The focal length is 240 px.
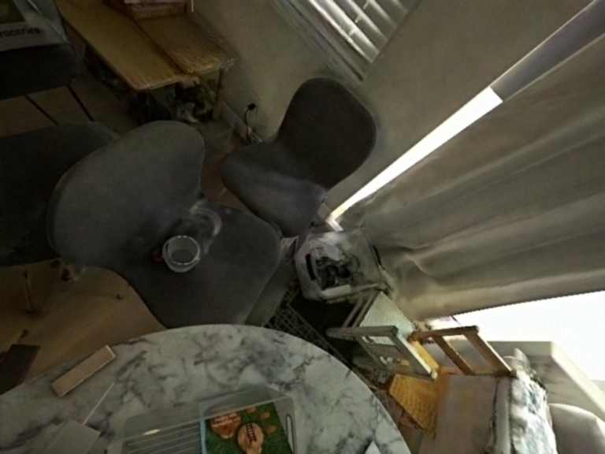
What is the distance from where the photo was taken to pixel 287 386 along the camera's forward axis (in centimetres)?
52.5

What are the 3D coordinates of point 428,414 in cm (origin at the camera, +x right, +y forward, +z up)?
(62.7, 121.8, -93.8)

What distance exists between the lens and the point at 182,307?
742 millimetres

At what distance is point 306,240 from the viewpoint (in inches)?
50.51

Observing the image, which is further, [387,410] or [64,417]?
[387,410]

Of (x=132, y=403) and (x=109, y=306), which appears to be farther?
(x=109, y=306)

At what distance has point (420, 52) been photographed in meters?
0.86

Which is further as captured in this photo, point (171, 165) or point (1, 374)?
point (1, 374)

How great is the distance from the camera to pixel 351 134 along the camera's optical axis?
1.05 m

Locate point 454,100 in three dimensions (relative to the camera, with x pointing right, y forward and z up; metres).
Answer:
(0.551, 0.886, 0.459)

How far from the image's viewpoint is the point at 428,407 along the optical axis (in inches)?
48.60

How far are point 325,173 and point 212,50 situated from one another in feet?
2.73

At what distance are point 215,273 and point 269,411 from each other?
1.586 ft

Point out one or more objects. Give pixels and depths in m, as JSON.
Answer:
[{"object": "chair", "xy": [310, 137], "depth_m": 1.146}, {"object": "tote bag", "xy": [42, 17], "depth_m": 0.803}, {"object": "clear plastic bin", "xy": [164, 432], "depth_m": 0.414}, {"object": "wooden bench", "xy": [188, 42], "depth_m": 1.165}]

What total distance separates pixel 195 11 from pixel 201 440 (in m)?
1.77

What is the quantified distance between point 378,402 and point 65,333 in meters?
1.15

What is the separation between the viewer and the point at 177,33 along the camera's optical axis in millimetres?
1158

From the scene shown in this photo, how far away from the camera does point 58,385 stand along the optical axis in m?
0.38
